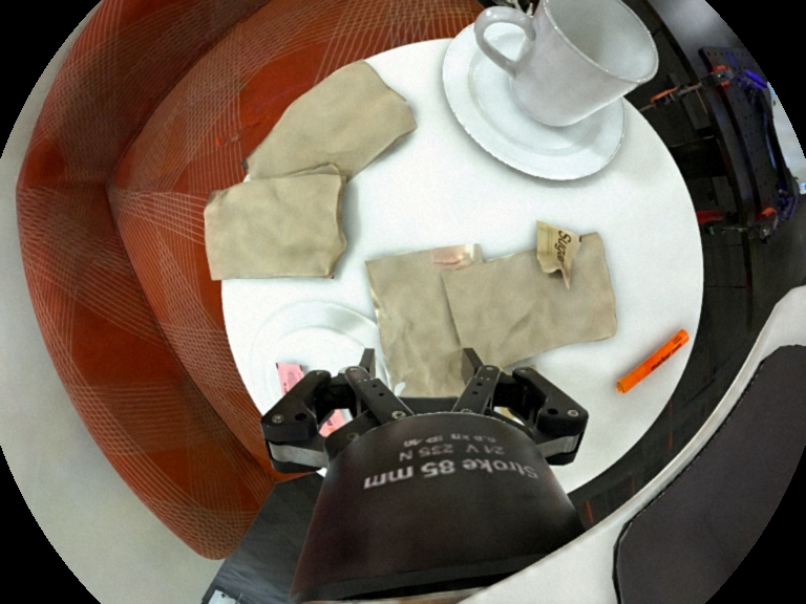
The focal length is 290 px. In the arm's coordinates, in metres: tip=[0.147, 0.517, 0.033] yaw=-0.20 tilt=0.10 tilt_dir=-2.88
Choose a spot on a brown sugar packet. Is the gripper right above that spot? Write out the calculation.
Brown sugar packet: pixel (555, 254)
Where the gripper would land: (421, 329)
Offset right in the picture ≈ 0.124 m
Offset up in the picture ≈ 0.075 m
Picture right, in the arm's axes = (cos(yaw), sin(yaw)) = (cos(-0.20), sin(-0.20)) = (0.980, -0.199)
Picture up, in the arm's axes = (-sin(yaw), cos(yaw)) = (0.199, 0.980)
Move = offset right × picture right + offset up × picture up = 0.124 × (0.980, -0.199) + 0.075 × (0.199, 0.980) = (0.136, 0.049) m
New position = tip + move = (0.147, 0.517) + (0.136, 0.049) = (0.283, 0.566) m
Distance to move = √(0.136² + 0.049²) = 0.145 m
Lined up (within 0.02 m)? 0.145 ≥ 0.02, so no
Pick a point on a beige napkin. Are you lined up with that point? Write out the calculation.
Beige napkin: pixel (541, 307)
Where the gripper would land: (421, 329)
Offset right in the picture ≈ 0.116 m
Offset up in the picture ≈ 0.023 m
Picture right, in the arm's axes = (cos(yaw), sin(yaw)) = (cos(-0.20), sin(-0.20)) = (0.980, -0.199)
Picture up, in the arm's axes = (-sin(yaw), cos(yaw)) = (0.199, 0.980)
Move = offset right × picture right + offset up × picture up = 0.116 × (0.980, -0.199) + 0.023 × (0.199, 0.980) = (0.118, -0.001) m
New position = tip + move = (0.147, 0.517) + (0.118, -0.001) = (0.265, 0.516) m
Distance to move = √(0.118² + (-0.001)²) = 0.118 m
Lined up (within 0.02 m)? 0.118 ≥ 0.02, so no
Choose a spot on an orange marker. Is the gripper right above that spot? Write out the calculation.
Orange marker: pixel (647, 369)
Where the gripper would land: (421, 329)
Offset right in the picture ≈ 0.268 m
Offset up in the picture ≈ -0.047 m
Picture right, in the arm's axes = (cos(yaw), sin(yaw)) = (cos(-0.20), sin(-0.20)) = (0.980, -0.199)
Picture up, in the arm's axes = (-sin(yaw), cos(yaw)) = (0.199, 0.980)
Move = offset right × picture right + offset up × picture up = 0.268 × (0.980, -0.199) + (-0.047) × (0.199, 0.980) = (0.253, -0.099) m
New position = tip + move = (0.147, 0.517) + (0.253, -0.099) = (0.400, 0.418) m
Distance to move = √(0.253² + (-0.099)²) = 0.272 m
Lined up (within 0.02 m)? 0.272 ≥ 0.02, so no
